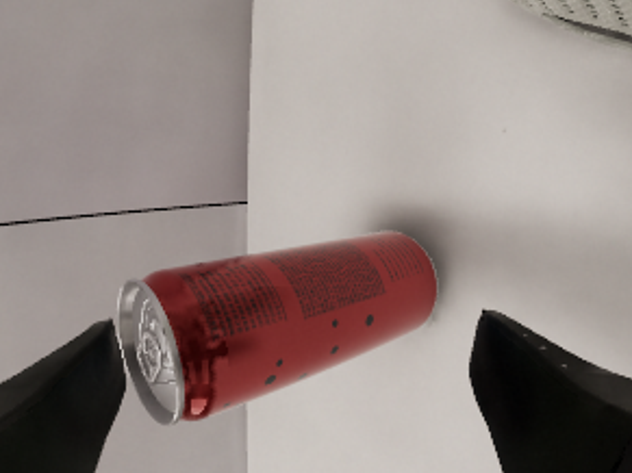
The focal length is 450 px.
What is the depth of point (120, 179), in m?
0.280
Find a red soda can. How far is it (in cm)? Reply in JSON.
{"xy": [211, 365], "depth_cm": 13.5}
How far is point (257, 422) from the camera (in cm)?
37.7
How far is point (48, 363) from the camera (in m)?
0.090
